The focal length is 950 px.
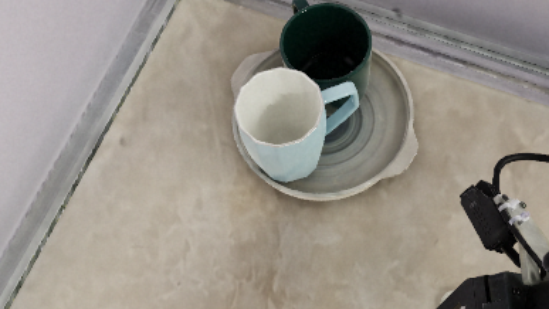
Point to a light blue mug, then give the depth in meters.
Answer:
(292, 118), 0.962 meters

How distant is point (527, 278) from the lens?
2.118ft

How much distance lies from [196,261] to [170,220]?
5.2 centimetres

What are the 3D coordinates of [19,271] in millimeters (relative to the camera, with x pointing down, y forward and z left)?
(118, 983, 256)

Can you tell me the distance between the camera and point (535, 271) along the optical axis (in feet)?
2.15

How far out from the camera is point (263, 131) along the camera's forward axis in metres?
0.96

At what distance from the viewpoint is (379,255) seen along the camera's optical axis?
0.93m

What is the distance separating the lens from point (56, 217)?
39.81 inches

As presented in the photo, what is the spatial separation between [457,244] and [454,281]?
0.124ft

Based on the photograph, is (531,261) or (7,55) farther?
(7,55)

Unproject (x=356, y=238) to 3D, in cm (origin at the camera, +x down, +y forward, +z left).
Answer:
(8.4, 94.1, -8.2)

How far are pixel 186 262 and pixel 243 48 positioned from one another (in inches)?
9.79

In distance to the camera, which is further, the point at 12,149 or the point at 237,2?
the point at 237,2

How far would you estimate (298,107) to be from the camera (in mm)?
942

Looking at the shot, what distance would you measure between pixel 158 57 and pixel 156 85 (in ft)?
0.12

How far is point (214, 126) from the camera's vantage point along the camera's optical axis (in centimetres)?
100.9

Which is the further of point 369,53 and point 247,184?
point 247,184

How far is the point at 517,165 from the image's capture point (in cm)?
95.5
